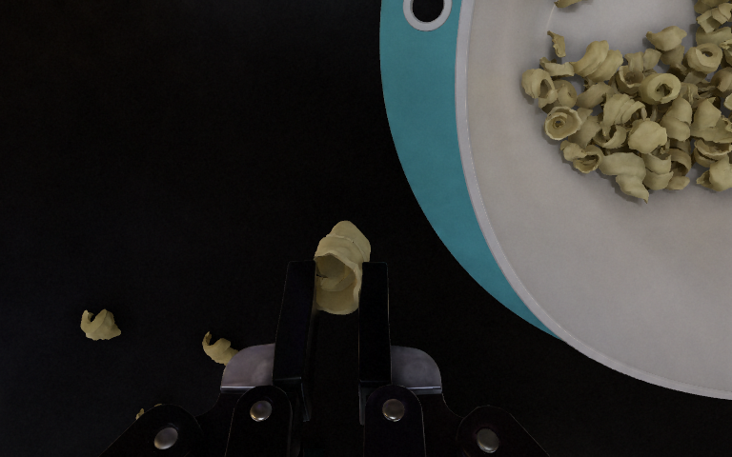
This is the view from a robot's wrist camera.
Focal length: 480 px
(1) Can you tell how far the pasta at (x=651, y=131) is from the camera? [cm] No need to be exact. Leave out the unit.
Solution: 27
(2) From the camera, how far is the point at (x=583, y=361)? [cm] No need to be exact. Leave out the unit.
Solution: 39
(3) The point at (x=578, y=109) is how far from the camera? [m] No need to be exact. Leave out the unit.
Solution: 0.29
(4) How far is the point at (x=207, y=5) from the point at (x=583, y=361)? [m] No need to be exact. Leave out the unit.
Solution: 0.38
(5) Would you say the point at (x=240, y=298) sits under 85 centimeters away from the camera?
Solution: Yep
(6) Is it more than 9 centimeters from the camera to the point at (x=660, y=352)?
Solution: Yep
